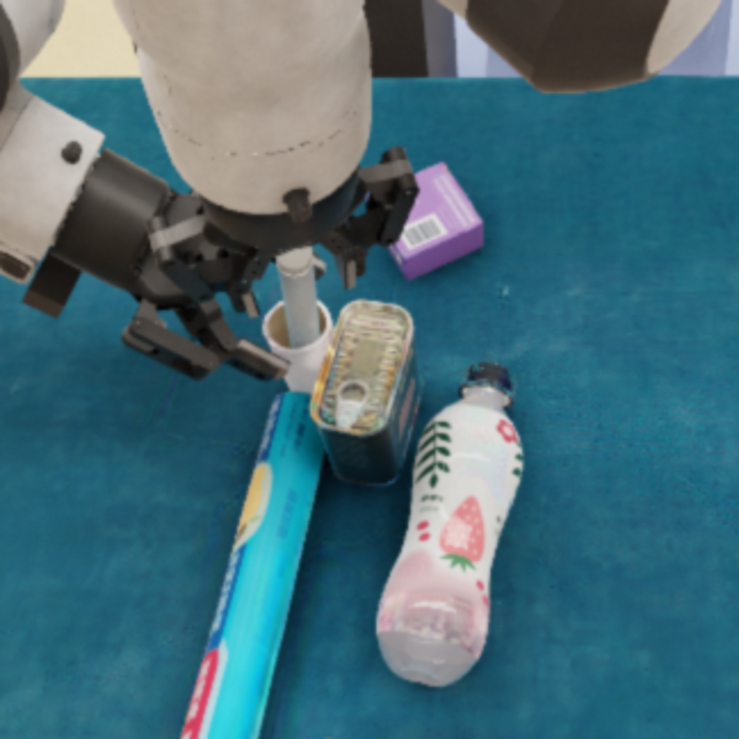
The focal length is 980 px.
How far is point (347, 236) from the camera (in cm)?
50.9
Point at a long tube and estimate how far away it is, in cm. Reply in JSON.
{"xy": [302, 331], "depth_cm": 63.0}
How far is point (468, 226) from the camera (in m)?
0.756
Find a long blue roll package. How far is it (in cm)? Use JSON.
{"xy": [240, 658], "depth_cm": 60.7}
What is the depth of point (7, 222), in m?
0.572
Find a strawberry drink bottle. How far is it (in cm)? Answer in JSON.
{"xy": [482, 443], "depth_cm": 62.6}
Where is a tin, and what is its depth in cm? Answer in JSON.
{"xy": [393, 434], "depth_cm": 65.2}
